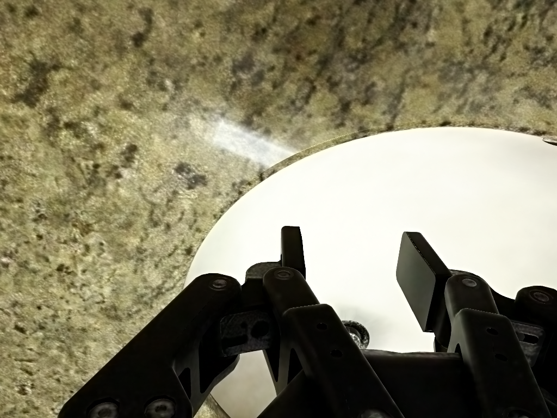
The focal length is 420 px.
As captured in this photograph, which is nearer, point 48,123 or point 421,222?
point 48,123

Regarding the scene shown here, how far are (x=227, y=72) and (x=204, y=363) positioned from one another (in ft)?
0.54

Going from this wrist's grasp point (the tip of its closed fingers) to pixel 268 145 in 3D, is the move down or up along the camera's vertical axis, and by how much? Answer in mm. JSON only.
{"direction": "up", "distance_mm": 54}

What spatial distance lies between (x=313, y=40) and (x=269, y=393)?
38.3 cm

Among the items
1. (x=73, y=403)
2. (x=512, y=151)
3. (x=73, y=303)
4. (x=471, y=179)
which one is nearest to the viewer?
(x=73, y=403)

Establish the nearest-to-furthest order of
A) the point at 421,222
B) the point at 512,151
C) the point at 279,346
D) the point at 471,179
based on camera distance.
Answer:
the point at 279,346 < the point at 512,151 < the point at 471,179 < the point at 421,222

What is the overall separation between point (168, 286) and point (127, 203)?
6.5cm

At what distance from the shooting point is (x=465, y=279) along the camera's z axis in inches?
4.98

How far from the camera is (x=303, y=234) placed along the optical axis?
43.1 centimetres

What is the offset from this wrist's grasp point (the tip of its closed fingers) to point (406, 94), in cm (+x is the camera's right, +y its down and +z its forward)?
(4.4, -8.1, 6.6)

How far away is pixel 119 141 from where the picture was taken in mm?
250

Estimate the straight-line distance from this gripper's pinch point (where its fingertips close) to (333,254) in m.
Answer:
0.28

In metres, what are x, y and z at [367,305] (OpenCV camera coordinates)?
(0.103, 0.111, 0.488)

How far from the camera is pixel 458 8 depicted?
22.0 centimetres

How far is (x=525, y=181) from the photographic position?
0.36 meters

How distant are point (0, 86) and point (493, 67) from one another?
0.27 meters

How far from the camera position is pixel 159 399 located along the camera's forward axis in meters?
0.08

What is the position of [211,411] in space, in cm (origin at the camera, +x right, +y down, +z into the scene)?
(-5.4, 16.4, 34.4)

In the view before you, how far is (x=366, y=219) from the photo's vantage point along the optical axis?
42.5 cm

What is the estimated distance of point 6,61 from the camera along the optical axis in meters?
0.23

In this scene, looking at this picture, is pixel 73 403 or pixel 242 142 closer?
pixel 73 403

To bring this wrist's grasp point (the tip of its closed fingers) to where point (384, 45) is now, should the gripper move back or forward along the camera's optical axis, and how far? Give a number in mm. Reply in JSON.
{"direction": "forward", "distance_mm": 55}

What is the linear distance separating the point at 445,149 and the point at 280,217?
15.8 cm

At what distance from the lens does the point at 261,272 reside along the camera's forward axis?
136 millimetres

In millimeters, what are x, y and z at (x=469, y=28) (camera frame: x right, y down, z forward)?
(101, -96, 224)

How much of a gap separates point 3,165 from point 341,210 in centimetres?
28.0
